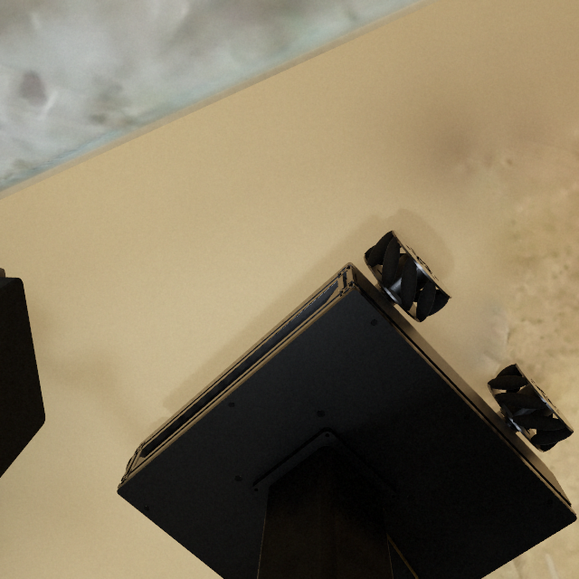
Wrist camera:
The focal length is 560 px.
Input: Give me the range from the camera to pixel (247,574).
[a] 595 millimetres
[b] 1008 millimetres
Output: [b]
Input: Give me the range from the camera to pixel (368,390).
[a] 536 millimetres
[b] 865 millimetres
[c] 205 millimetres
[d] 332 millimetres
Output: [b]
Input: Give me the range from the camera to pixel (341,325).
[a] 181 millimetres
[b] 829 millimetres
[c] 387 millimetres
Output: [b]
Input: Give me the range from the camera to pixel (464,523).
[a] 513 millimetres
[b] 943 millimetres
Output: [b]
